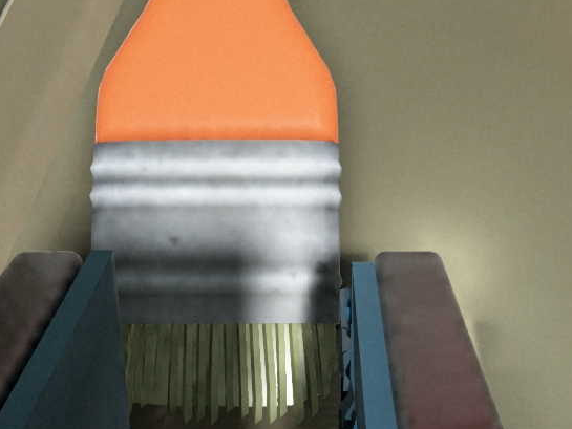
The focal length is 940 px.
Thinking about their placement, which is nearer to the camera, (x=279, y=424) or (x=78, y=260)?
(x=78, y=260)

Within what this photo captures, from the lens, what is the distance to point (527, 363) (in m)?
0.127

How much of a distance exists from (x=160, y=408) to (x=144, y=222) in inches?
1.00

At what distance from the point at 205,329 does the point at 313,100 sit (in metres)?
0.035

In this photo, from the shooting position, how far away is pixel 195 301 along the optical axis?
5.06 inches

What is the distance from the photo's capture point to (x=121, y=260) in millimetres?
130

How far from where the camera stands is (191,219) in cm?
13.0

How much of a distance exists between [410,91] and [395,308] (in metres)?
0.080

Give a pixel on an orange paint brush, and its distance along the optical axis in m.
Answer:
[211, 303], 0.128 m

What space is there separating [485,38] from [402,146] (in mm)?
25

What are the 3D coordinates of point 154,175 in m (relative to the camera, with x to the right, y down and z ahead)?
(-0.018, -0.005, 0.132)

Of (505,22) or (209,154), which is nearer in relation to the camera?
(209,154)

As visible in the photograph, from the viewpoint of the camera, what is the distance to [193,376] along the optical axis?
0.127 meters

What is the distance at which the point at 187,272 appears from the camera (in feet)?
0.424

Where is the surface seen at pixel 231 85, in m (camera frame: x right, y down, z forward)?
(-0.008, -0.018, 0.134)

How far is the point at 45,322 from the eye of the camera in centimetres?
7.4

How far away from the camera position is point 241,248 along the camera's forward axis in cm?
12.9

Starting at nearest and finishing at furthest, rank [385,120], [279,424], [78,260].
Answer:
[78,260] < [279,424] < [385,120]
